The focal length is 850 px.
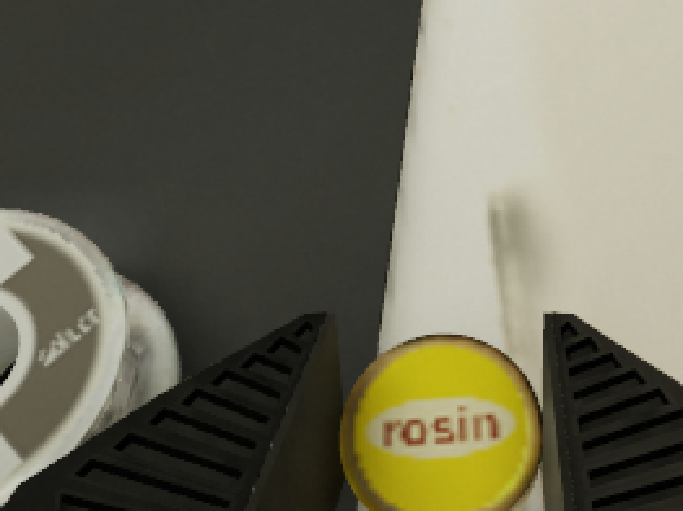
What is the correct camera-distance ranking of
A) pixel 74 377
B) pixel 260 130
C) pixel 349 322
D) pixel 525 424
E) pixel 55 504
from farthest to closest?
pixel 260 130 → pixel 349 322 → pixel 74 377 → pixel 525 424 → pixel 55 504

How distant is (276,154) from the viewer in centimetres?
20.6

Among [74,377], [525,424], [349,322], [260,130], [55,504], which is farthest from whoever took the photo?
[260,130]

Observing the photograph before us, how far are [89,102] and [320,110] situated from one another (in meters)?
0.056

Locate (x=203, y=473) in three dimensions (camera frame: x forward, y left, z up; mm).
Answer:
(98, 14, -23)

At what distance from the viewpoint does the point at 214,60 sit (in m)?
0.220

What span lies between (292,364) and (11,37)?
0.517 ft

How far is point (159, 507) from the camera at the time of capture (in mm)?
92

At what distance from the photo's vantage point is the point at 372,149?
202 millimetres

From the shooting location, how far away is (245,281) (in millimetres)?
194

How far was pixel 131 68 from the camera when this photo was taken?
8.78 inches

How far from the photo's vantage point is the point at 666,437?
0.091m

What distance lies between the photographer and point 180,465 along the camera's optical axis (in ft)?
0.326

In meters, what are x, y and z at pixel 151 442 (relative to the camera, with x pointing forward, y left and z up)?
(0.102, 0.020, -0.021)

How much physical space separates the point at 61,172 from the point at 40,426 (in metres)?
0.076

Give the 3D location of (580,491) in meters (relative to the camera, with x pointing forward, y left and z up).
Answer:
(0.085, -0.024, -0.024)

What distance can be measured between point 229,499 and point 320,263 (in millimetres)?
104

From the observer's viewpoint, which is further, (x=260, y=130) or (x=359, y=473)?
(x=260, y=130)

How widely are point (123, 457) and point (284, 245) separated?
0.100 m

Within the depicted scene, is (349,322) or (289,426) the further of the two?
(349,322)

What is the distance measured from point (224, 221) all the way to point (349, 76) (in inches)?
1.84

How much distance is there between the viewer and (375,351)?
0.596ft

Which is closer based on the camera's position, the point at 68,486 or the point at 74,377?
the point at 68,486
